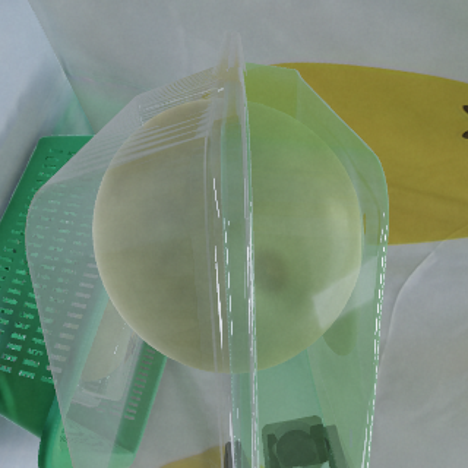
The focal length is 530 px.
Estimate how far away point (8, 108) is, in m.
0.370
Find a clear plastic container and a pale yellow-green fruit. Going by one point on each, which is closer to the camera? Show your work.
Clear plastic container: pixel (157, 243), depth ~ 9.1 cm
Pale yellow-green fruit: pixel (179, 114), depth ~ 12.6 cm
Depths: 9.1 < 12.6
Closer to the camera: clear plastic container
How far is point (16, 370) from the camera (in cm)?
33.5
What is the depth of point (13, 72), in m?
0.366
